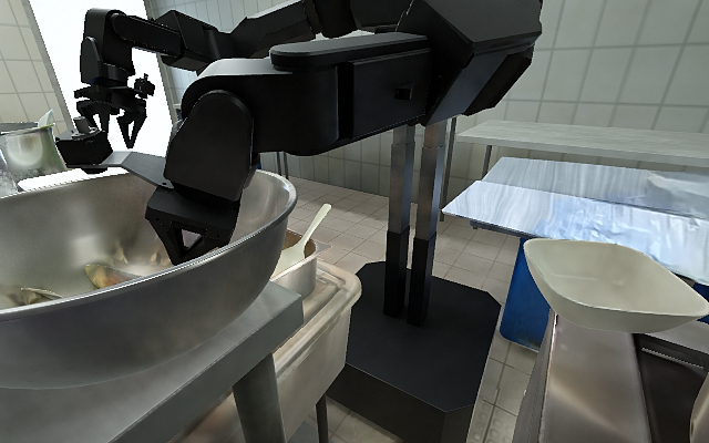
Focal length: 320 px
The white bowl at 616,291 has a depth from the camera of 40.4 centimeters.
The nearer to the camera, of the spot at 205,187 and the spot at 541,173, is the spot at 205,187.
In this image, the depth of the spot at 524,263 is roughly 121.0 centimeters.
The distance from the camera to the spot at 414,356 minus the distance to the spot at 129,19 comes out to 40.0 centimeters.
Along the camera's viewing axis, the spot at 481,187 is 131.9 centimeters out.
The spot at 291,45 is at a depth of 24.1 centimeters.
The distance separating the white bowl at 616,291 and the spot at 541,173 is roughly 101.0 centimeters.
